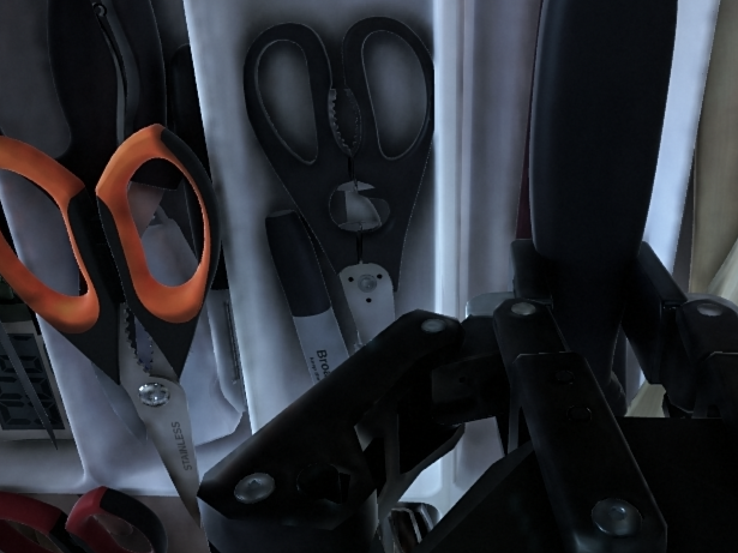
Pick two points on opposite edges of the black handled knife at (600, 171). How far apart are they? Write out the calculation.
Real size ≈ 2.9 cm
Edge pixels: (529, 162), (654, 178)
Size in the image = √((654 − 529)² + (178 − 162)²) = 126 px
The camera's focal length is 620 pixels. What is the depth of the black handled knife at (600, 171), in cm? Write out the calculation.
Distance from the camera = focal length × real size ÷ size in the image = 620 × 2.9 ÷ 126 = 14.3 cm
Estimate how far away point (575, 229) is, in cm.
14.9
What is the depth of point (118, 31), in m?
0.26
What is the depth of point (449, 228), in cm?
26.1
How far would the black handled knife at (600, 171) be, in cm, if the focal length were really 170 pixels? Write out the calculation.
Distance from the camera = focal length × real size ÷ size in the image = 170 × 2.9 ÷ 126 = 3.9 cm
